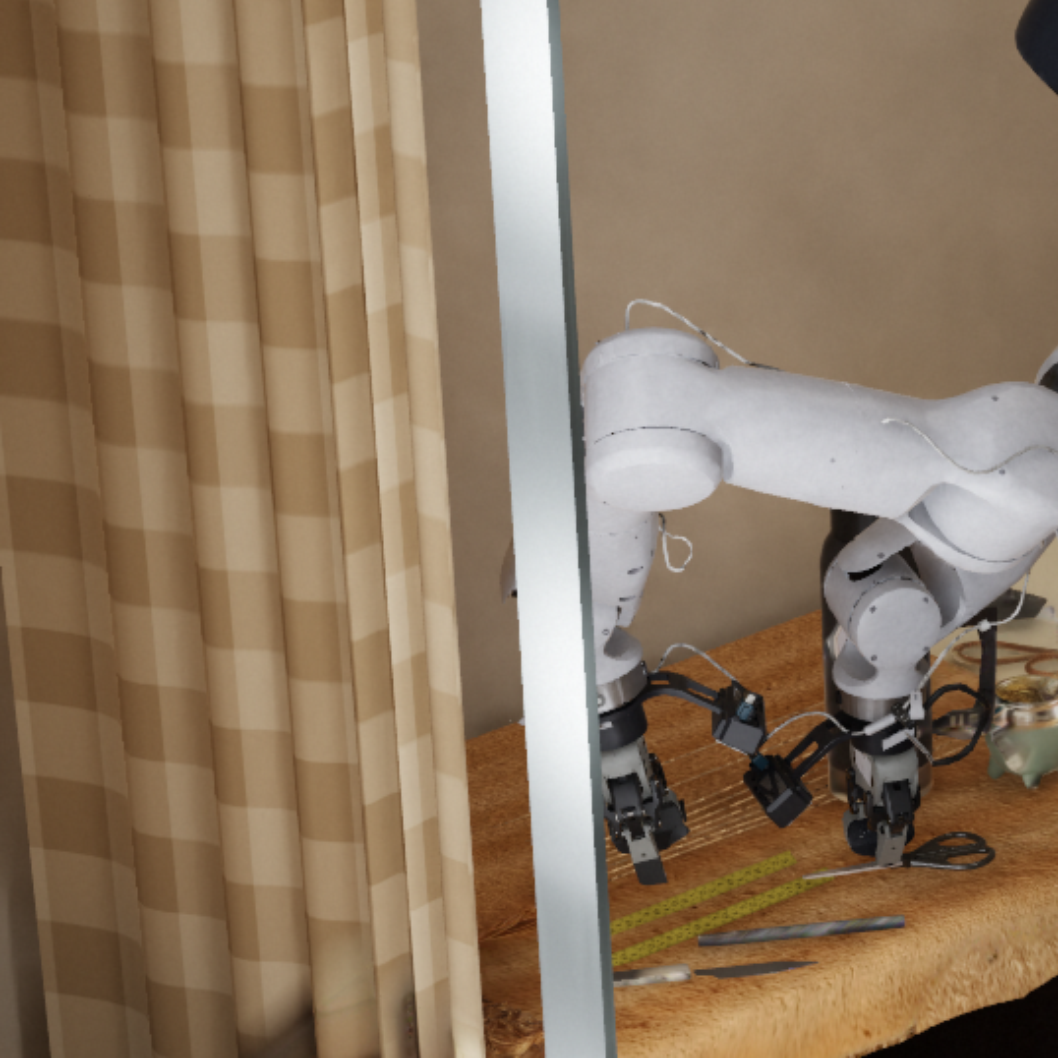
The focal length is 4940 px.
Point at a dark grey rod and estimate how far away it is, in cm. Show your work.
Pixel: (819, 929)
Edge pixels: (698, 941), (904, 921)
Size in pixels = √((904 − 698)² + (941 − 921)²) = 207 px
True size ≈ 17.6 cm
Distance = focal length × true size ÷ size in pixels = 4940 × 17.6 ÷ 207 = 420.0 cm
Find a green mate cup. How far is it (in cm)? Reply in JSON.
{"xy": [1043, 746], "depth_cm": 440.5}
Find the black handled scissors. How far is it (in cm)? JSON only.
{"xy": [927, 856], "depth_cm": 423.9}
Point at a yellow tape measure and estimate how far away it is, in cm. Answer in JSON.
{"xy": [760, 899], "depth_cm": 423.2}
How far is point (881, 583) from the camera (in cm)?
407.3
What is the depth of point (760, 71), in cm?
467.0
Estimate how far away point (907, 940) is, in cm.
416.7
